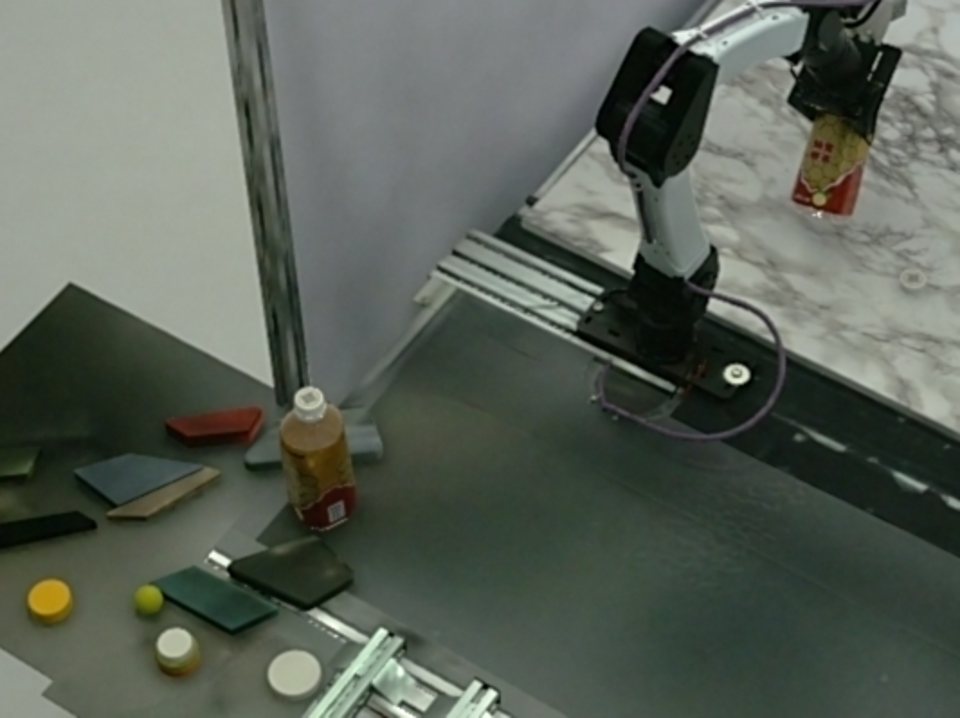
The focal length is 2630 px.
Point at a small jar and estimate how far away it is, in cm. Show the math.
Location: (181, 659)
Edge pixels: (171, 630), (182, 676)
Span in the image = √((182 - 171)² + (676 - 630)²) = 47 px
True span ≈ 4.8 cm
Distance from the camera = focal length · true span / span in the image = 2630 · 4.8 / 47 = 268.6 cm
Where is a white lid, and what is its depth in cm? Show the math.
Location: (289, 670)
Edge pixels: (268, 674), (320, 674)
Span in the image = 320 - 268 = 52 px
True span ≈ 5.3 cm
Distance from the camera = focal length · true span / span in the image = 2630 · 5.3 / 52 = 268.1 cm
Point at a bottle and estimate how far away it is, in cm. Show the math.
Location: (816, 184)
Edge pixels: (801, 160), (862, 179)
Span in the image = √((862 - 801)² + (179 - 160)²) = 64 px
True span ≈ 7.3 cm
Distance from the camera = focal length · true span / span in the image = 2630 · 7.3 / 64 = 300.0 cm
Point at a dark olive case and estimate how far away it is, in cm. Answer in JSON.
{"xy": [305, 576], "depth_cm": 275.0}
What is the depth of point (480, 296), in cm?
303.3
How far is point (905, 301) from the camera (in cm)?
298.2
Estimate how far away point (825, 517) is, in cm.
278.0
